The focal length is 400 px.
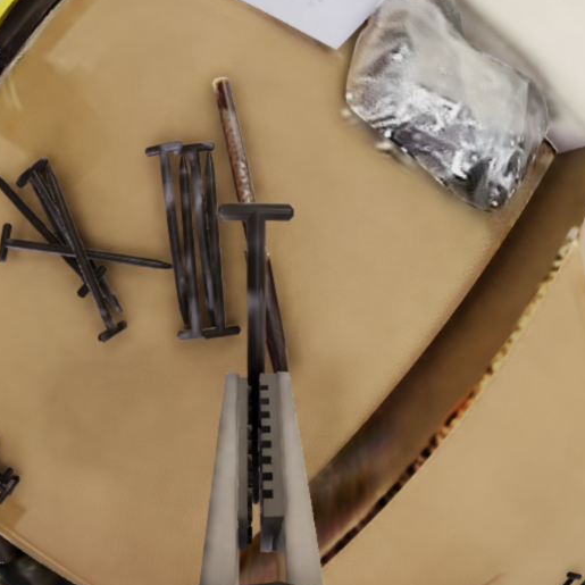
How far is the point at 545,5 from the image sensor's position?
13.4cm

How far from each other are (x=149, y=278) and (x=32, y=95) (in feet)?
0.403

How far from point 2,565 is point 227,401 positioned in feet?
1.764

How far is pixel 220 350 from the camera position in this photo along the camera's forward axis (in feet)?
0.643

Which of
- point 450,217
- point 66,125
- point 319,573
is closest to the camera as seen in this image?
point 319,573

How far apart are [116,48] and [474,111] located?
0.581ft

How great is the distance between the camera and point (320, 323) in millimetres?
201

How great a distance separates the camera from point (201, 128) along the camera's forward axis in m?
0.181

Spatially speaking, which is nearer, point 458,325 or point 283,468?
point 283,468

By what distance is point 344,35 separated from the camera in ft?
0.598

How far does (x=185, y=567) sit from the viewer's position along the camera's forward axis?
0.693ft

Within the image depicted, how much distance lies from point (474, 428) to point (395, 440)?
0.151 feet

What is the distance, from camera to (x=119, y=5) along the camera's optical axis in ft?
0.542

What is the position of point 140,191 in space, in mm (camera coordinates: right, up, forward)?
(-72, 50, 181)

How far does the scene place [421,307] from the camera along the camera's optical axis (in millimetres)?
207

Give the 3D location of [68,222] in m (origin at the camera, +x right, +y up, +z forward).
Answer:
(-0.101, 0.035, 0.162)

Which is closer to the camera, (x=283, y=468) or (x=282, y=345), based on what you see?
(x=283, y=468)

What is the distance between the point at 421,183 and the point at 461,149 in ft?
0.096

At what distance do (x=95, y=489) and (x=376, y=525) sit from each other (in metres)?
0.161

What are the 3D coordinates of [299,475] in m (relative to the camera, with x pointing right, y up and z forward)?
(0.002, -0.037, 0.076)

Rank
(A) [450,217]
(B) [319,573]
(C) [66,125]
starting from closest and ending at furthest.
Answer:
(B) [319,573], (C) [66,125], (A) [450,217]

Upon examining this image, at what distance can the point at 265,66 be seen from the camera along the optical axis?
0.181 metres

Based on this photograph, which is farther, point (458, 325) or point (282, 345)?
point (458, 325)
